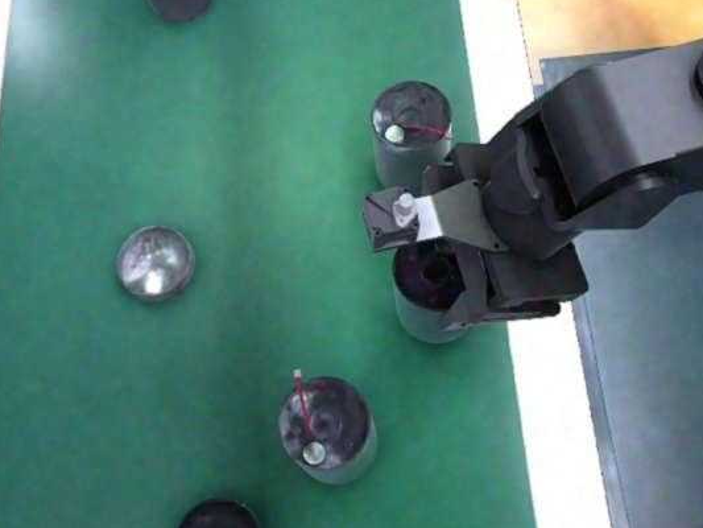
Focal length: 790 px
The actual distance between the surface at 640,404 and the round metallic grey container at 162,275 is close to 36.8 centimeters.
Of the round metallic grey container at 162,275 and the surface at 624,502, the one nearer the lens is the surface at 624,502.
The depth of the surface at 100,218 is 65.5 centimeters.
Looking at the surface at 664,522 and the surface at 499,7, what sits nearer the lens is the surface at 664,522.
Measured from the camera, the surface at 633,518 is 53.4 centimeters away.
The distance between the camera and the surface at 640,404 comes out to 56.0 centimeters.
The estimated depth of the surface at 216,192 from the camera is 65.5 centimeters.
